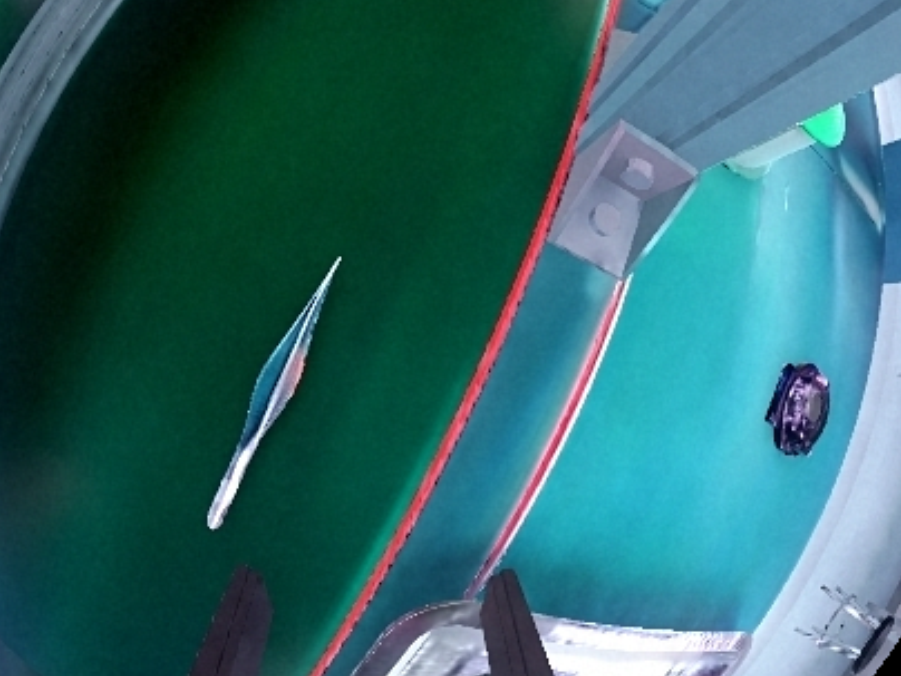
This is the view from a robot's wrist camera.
Which direction and how far sideways to align the fingertips with the tweezers at 282,384 in centimetres? Return JSON. Count right as positive. Answer: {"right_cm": -3.5}
Which direction and how far sideways to align the fingertips with the surface at 795,139 in centimetres? Return JSON. Use signs: + is right. Answer: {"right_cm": 17.8}
How far forward until the jaws are level with the tweezers at 282,384 in centimetres? Return JSON. Answer: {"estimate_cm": 6.2}
Is the gripper going to be short of the surface at 795,139 even after moving 3 cm in the direction it points? Return JSON. Answer: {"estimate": true}
The tweezers at 282,384 relative to the end effector axis, up/down, as seen from the wrist camera in centimetres? Return JSON. Use signs: + is down. Answer: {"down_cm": -4.0}
